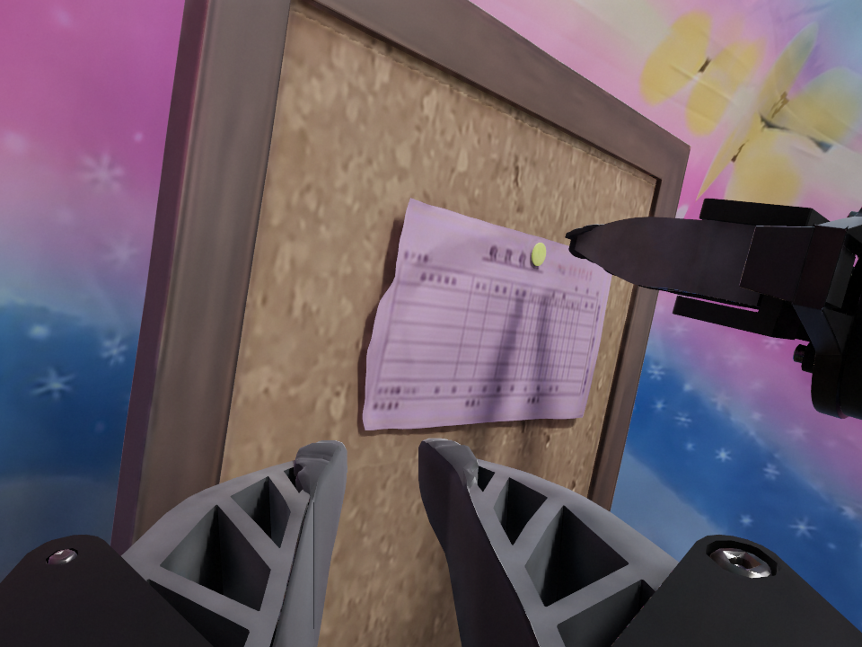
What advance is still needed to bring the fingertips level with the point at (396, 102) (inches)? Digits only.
4.3
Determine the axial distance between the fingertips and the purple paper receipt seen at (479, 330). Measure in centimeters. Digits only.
14.1
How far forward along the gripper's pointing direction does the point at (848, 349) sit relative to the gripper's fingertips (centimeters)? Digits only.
5.1
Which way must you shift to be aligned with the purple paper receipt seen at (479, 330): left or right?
right
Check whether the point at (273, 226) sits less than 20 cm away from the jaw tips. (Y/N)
Y
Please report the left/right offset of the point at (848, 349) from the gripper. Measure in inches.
right: 5.0
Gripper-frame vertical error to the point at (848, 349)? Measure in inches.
up: 0.5
